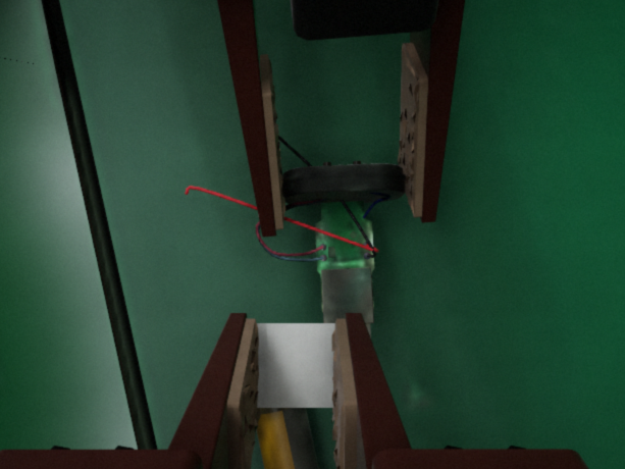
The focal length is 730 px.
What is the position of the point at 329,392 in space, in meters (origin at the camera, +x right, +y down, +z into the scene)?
(0.004, 0.033, 0.155)

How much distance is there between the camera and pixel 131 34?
24.0cm

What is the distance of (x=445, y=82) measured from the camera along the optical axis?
16.6 cm

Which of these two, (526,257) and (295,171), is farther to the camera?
(526,257)

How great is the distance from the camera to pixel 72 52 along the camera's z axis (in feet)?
0.785

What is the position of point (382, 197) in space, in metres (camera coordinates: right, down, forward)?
(0.019, -0.010, 0.200)

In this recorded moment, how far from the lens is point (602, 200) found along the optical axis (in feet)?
0.765

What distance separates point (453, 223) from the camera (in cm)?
23.3

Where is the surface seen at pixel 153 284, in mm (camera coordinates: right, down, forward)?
(-50, 16, 231)

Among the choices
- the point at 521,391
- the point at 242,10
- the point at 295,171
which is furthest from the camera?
the point at 521,391

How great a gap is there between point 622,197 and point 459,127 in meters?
0.056

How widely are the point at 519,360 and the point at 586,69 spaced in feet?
0.314

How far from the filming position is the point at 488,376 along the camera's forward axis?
0.228 metres

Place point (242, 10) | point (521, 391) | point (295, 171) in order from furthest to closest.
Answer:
point (521, 391)
point (295, 171)
point (242, 10)

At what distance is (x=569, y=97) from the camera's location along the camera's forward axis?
0.237m

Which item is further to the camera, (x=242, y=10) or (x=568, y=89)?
(x=568, y=89)

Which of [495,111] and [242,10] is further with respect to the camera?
[495,111]

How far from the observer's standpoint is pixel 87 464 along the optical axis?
87 mm

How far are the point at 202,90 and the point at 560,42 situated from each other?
0.117m

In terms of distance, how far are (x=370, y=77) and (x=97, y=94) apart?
3.49 inches

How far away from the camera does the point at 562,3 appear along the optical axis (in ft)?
0.787

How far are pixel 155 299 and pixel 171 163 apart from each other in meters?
0.044

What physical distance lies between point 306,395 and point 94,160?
0.122 metres
